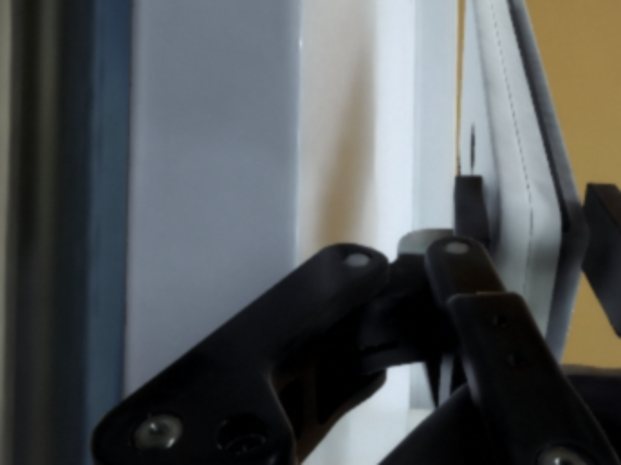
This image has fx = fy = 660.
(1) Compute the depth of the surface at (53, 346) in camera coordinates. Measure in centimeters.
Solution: The depth is 23.0 centimeters.
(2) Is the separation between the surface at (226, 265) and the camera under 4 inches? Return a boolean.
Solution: False
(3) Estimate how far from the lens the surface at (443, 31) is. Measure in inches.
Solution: 29.3 inches from the camera.
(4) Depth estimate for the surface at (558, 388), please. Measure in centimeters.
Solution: I'd estimate 7.8 centimeters.
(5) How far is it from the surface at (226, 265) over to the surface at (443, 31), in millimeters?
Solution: 638 millimeters
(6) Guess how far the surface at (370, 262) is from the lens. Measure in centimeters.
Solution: Depth: 11.6 centimeters.
